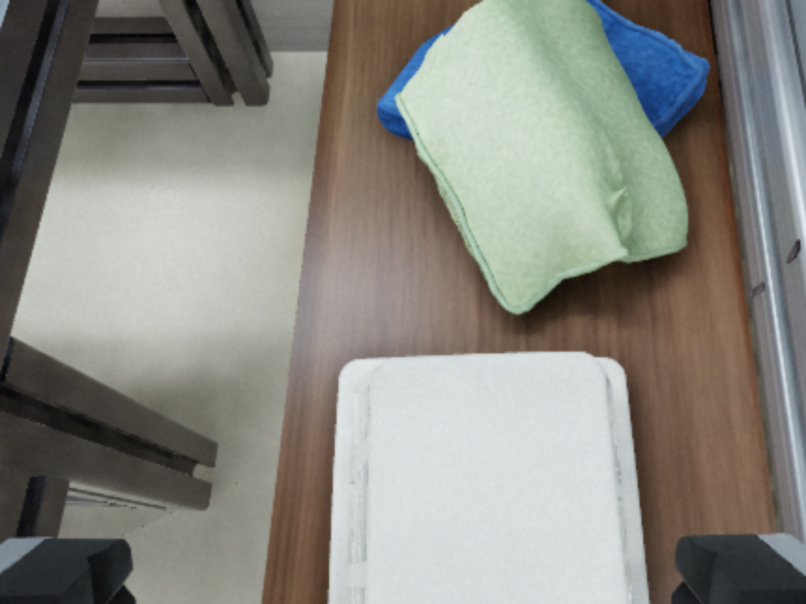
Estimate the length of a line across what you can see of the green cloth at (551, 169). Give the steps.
Actual size ≈ 10.3 cm
Edges: (470, 9), (601, 267)
Apparent size = √((601 - 470)² + (267 - 9)²) = 289 px
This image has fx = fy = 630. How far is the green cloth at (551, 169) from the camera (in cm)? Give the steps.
Distance from the camera = focal length × actual size / apparent size = 630 × 10.3 / 289 = 22.5 cm
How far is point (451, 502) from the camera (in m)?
0.153
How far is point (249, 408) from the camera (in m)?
0.367
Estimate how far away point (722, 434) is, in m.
0.220
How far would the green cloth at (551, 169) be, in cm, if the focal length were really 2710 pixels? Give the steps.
Distance from the camera = focal length × actual size / apparent size = 2710 × 10.3 / 289 = 96.6 cm
